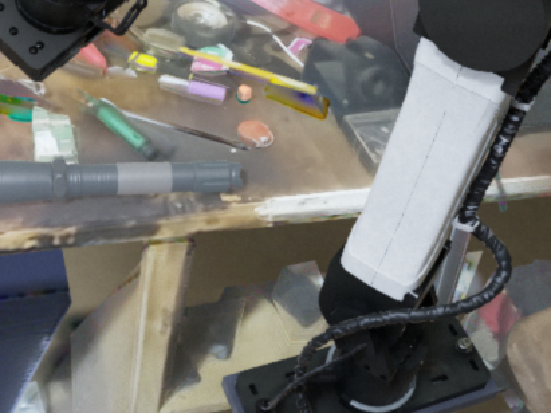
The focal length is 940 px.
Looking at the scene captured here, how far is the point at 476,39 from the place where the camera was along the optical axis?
0.44 meters

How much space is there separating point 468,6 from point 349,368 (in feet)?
1.08

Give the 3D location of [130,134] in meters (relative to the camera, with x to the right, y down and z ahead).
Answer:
(-0.133, -0.066, 0.870)

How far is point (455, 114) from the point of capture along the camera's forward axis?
1.632 ft

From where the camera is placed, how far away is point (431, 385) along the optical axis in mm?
732

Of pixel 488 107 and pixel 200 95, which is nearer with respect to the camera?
pixel 488 107

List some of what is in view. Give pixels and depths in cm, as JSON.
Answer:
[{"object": "green screwdriver", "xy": [125, 125], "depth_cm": 87.5}, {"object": "purple white stick", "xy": [177, 86], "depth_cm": 93.2}]

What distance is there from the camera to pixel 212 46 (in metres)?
0.99

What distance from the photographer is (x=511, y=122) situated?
0.51m

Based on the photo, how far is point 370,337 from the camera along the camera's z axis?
61.9 cm

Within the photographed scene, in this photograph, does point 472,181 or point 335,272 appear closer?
point 472,181

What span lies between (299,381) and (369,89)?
42.2 cm

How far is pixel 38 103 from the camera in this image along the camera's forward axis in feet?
2.90

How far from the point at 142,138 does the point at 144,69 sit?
11.2 cm

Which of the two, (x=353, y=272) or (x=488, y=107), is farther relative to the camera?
(x=353, y=272)

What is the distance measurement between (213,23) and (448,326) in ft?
1.37

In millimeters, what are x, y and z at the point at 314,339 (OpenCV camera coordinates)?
(25, 87, 610)

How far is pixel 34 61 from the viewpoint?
66.8 cm
